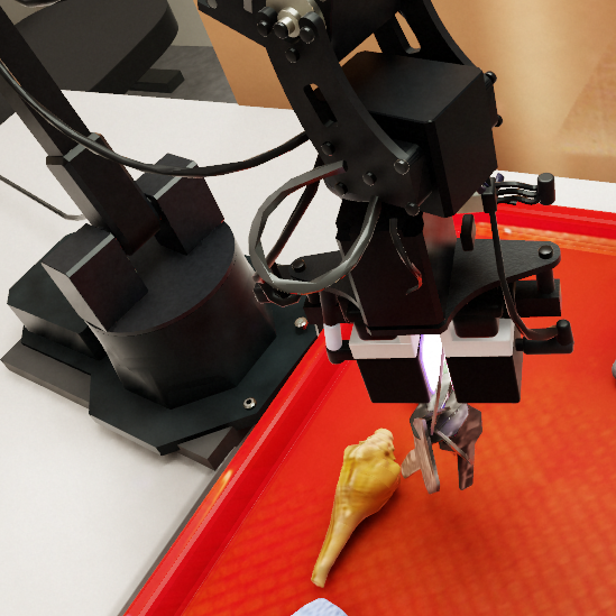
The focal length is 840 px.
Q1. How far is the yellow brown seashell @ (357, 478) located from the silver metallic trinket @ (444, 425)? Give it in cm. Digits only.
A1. 7.1

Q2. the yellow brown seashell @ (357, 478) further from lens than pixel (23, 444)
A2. No.

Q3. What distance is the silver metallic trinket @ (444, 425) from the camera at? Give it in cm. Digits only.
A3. 37.4

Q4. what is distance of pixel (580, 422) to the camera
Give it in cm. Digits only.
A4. 44.1

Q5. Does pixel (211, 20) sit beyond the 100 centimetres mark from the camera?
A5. No.

